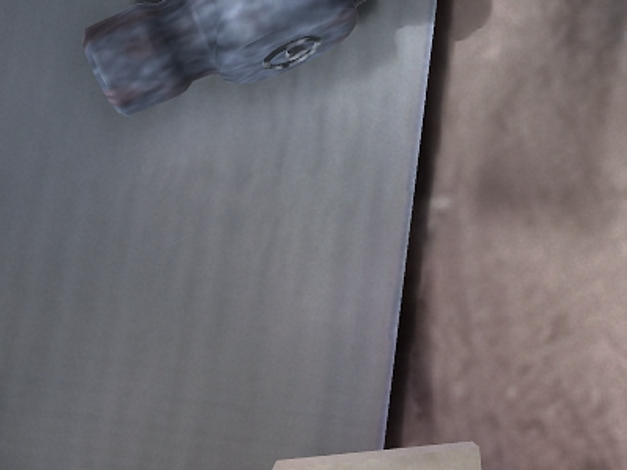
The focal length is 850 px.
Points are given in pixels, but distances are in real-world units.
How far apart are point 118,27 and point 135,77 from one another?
0.013 metres

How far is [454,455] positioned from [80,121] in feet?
0.482

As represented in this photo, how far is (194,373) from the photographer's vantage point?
0.227 meters

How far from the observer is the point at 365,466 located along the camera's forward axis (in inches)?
5.38

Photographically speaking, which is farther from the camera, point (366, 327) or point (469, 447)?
point (366, 327)

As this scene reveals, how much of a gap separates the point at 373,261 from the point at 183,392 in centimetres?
6.2

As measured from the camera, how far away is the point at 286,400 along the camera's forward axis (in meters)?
0.226

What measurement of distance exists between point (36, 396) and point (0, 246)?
0.042 meters

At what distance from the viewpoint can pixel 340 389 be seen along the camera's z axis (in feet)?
0.742

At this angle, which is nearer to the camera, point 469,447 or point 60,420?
point 469,447

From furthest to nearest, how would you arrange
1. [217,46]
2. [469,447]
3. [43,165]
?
[43,165], [217,46], [469,447]

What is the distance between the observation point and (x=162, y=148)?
9.26 inches

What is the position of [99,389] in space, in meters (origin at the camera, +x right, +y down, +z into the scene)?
(-0.057, 0.041, 0.227)

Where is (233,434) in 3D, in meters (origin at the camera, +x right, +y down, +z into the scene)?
(-0.021, 0.053, 0.225)

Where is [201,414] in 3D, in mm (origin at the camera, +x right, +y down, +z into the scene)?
(-30, 48, 226)

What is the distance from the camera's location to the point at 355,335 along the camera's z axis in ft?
0.748

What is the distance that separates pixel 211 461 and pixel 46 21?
130 mm

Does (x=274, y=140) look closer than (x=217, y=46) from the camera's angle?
No

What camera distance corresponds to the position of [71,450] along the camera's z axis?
22.5 centimetres

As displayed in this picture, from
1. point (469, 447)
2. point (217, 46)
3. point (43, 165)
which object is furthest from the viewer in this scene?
point (43, 165)

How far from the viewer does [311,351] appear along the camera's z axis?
228 mm

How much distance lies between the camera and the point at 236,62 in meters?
0.214

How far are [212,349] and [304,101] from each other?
0.073 meters
